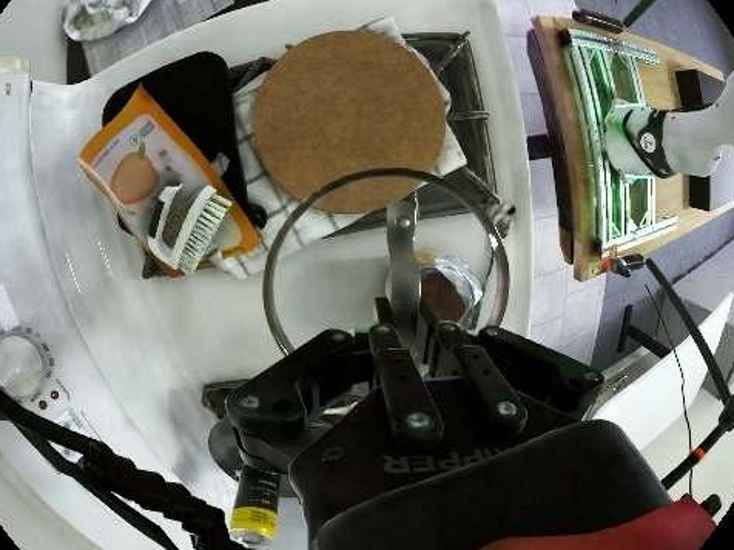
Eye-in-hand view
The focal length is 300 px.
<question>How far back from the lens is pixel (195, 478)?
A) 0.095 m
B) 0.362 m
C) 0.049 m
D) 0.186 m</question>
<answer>B) 0.362 m</answer>
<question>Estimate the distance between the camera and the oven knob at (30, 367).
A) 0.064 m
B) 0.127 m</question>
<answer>B) 0.127 m</answer>
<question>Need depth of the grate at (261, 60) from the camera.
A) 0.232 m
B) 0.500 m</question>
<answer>A) 0.232 m</answer>
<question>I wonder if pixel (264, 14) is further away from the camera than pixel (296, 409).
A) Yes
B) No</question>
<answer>A) Yes</answer>
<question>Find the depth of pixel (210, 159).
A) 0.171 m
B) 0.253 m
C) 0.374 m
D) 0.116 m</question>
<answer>B) 0.253 m</answer>
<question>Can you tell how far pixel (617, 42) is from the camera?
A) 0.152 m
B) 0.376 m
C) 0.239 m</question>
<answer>B) 0.376 m</answer>
